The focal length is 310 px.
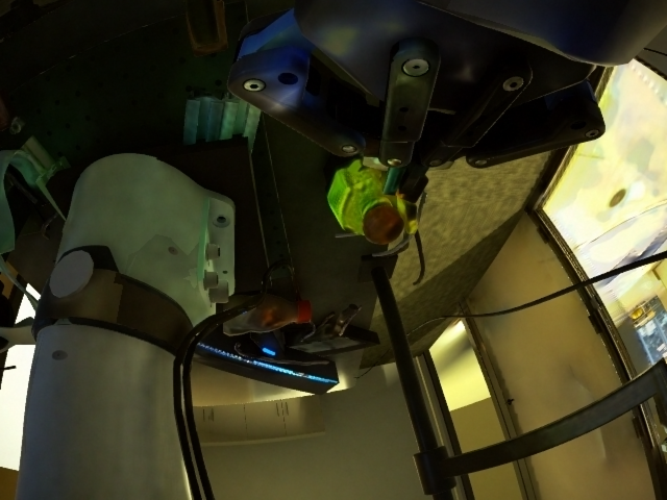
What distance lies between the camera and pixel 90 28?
153mm

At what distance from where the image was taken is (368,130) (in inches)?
4.30

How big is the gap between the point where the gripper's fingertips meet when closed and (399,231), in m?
0.114

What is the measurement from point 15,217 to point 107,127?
0.173 metres

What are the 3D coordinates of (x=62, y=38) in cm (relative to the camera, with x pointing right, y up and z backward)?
(-22.6, 17.7, -14.7)

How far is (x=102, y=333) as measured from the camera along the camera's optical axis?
0.133 metres

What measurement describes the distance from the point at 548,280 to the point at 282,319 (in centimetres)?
184.3

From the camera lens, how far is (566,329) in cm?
147.8

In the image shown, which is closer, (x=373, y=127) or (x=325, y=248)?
(x=373, y=127)

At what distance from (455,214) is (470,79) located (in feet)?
5.794

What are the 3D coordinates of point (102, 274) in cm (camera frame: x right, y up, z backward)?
(-13.4, -1.4, -14.8)

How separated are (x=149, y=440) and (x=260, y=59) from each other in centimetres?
17.1

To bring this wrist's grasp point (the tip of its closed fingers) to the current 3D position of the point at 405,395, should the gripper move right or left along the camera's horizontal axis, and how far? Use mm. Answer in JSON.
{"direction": "right", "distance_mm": 54}

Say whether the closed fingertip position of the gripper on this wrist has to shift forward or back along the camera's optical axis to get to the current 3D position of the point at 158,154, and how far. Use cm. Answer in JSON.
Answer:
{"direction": "forward", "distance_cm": 5.3}

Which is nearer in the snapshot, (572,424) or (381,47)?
(381,47)

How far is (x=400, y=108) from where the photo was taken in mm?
82

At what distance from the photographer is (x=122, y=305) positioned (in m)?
0.146

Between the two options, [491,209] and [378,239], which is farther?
[491,209]

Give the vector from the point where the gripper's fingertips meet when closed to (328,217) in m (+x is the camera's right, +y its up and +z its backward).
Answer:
(-0.039, 0.000, -0.217)

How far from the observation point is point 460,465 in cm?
25.3

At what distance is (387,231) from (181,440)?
0.218 metres

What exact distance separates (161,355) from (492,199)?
185.5 cm

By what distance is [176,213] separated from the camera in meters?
0.212

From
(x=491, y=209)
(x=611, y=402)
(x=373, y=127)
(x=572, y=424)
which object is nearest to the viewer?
(x=373, y=127)

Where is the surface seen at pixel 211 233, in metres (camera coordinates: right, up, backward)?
(-0.114, 0.015, -0.278)

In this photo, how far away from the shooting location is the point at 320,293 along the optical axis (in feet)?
1.678

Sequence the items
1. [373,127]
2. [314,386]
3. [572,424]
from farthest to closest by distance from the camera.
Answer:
[314,386] → [572,424] → [373,127]
